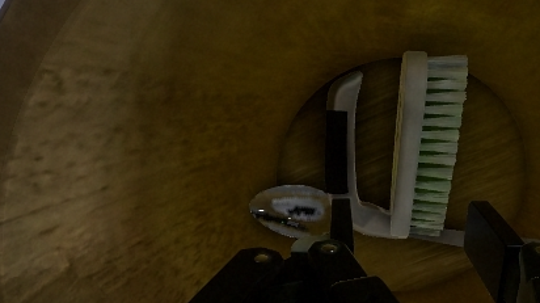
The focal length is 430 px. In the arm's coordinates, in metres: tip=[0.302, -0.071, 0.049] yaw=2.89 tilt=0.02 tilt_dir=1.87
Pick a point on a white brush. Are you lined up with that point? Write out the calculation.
White brush: pixel (431, 160)
Spot straight below the gripper: (379, 151)
Offset right in the image ≈ 0.022 m
Offset up in the image ≈ 0.008 m (measured parallel to the ground, though from here the point appears below the landing spot)
Image right, in the arm's axes = (cos(yaw), sin(yaw)) = (cos(2.89), sin(2.89)) = (-0.969, 0.249)
Image up, in the arm's axes = (-sin(yaw), cos(yaw)) = (-0.249, -0.969)
Move = offset right * image right + offset up * image up = 0.022 * (-0.969, 0.249) + 0.008 * (-0.249, -0.969) = (-0.023, -0.002) m
New position = tip + move = (0.302, -0.071) + (-0.023, -0.002) = (0.279, -0.073) m
Length of the move = sqrt((-0.023)^2 + (-0.002)^2) = 0.023 m
Lined up (within 0.02 m)? 0.023 >= 0.02, so no
